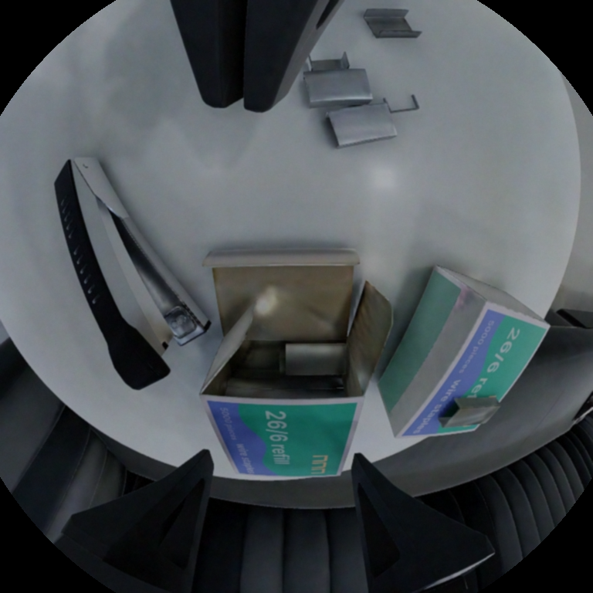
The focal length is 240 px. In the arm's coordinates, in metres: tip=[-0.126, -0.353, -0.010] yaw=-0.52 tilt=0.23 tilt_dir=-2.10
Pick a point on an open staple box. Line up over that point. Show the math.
Open staple box: at (272, 283)
Where the gripper would land: (283, 418)
Error right in the image ≈ -0.002 m
Error up in the image ≈ 0.080 m
Image right, in the arm's axes = (cos(yaw), sin(yaw)) = (cos(-0.52), sin(-0.52)) = (0.868, -0.497)
Image up, in the arm's axes = (-sin(yaw), cos(yaw)) = (0.497, 0.868)
Move = error right * image right + error up * image up = -0.002 * (0.868, -0.497) + 0.080 * (0.497, 0.868) = (0.038, 0.070) m
Goal = tip + move = (-0.126, -0.353) + (0.038, 0.070) = (-0.088, -0.283) m
Length of the move = sqrt(0.038^2 + 0.070^2) = 0.080 m
Lined up before the move (within 0.02 m)? 0.080 >= 0.02, so no
